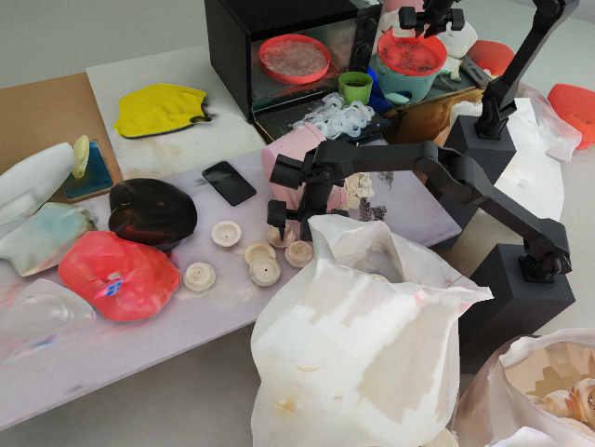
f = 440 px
The distance between the lens and the spot at pixel <467, 350> is 119.4 cm.
The distance between the lens and the black pouch seen at <162, 210> is 104.8 cm.
The distance between the lens and the yellow cloth seen at <165, 110> is 133.1 cm.
